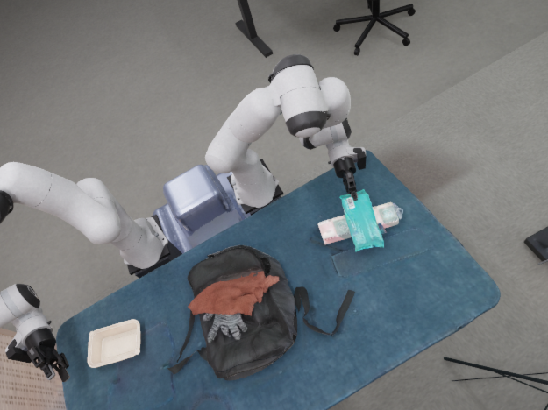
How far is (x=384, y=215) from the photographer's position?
1.327 meters

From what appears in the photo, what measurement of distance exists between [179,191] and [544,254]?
5.770ft

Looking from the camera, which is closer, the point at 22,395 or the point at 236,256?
the point at 236,256

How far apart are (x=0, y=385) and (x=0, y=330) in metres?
0.258

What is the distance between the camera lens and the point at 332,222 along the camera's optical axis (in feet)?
4.457

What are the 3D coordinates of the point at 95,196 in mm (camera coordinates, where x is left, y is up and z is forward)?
(563, 26, 1190)

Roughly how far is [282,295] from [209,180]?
604mm

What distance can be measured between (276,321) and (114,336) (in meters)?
0.599

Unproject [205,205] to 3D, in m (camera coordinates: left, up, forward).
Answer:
(0.281, -0.001, 1.561)

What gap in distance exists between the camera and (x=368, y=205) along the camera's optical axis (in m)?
1.315

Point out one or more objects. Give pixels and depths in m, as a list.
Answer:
- grey striped glove (220, 318): 1.240 m
- pastel tissue pack (327, 231): 1.343 m
- teal wet wipes pack (368, 236): 1.270 m
- black bag (275, 332): 1.193 m
- reddish brown cloth (235, 297): 1.263 m
- large beige food tray (118, 348): 1.327 m

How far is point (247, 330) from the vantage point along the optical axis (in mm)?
1218

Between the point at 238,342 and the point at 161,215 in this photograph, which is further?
the point at 161,215

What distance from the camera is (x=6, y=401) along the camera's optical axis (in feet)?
5.151

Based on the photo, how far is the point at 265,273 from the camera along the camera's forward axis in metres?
1.286

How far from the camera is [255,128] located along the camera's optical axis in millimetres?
1037

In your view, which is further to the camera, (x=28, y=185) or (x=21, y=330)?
(x=21, y=330)

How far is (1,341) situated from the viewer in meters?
1.715
